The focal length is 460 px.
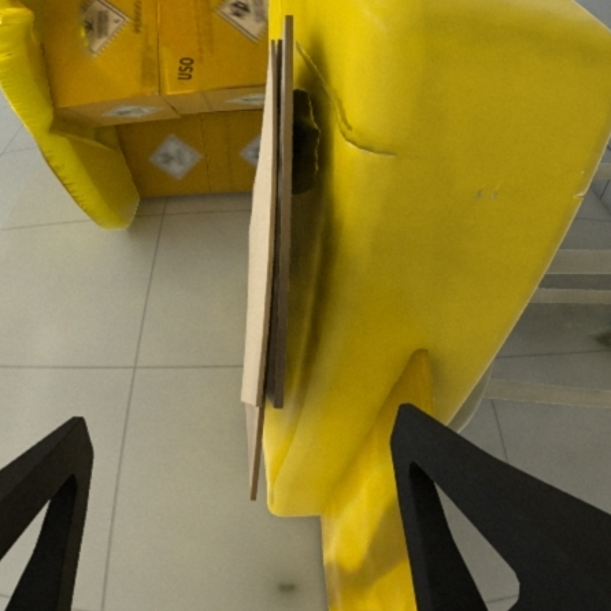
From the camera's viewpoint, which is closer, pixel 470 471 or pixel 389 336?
pixel 470 471

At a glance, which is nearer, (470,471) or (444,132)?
(470,471)

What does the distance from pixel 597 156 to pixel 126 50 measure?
545 millimetres

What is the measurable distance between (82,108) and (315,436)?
50.5 centimetres

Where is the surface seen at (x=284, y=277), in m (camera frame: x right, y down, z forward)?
(-0.007, -0.010, 0.164)

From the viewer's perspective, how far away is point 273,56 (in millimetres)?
181

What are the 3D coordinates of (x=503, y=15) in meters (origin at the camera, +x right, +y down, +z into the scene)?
(0.065, -0.089, 0.117)

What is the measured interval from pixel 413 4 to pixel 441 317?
143mm

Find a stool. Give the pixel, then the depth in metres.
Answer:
(563, 260), 0.368 metres

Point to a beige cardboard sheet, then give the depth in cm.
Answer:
(260, 363), 15.4 cm

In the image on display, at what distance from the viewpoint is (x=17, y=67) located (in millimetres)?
434

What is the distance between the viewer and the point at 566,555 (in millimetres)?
49

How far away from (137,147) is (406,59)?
0.731 metres

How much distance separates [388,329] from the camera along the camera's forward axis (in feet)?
0.730

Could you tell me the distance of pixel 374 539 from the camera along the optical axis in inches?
11.61

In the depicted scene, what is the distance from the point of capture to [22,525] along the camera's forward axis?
0.065 m

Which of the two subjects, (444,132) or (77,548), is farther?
(444,132)

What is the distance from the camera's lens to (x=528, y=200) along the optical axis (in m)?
0.166

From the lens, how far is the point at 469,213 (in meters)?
0.170

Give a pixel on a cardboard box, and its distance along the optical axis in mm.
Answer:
(115, 60), 494 mm

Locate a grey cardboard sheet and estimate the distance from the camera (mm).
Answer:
(281,313), 163 mm
